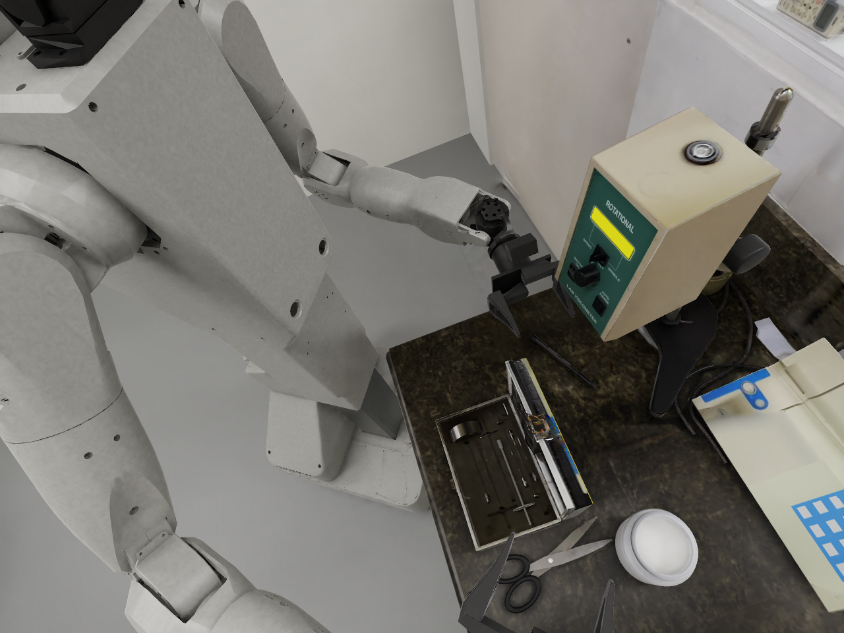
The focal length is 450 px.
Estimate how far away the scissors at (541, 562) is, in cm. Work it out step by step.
Real size: about 16.4 cm
Edge pixels: (507, 590), (595, 519)
Size in the image = sqrt((595 - 507)^2 + (590 - 519)^2) = 113 px
Depth = focal length * real size / size in the image = 450 * 16.4 / 113 = 65.3 cm
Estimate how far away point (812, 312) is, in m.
0.678
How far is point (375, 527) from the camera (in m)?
1.591
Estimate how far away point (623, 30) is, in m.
0.950
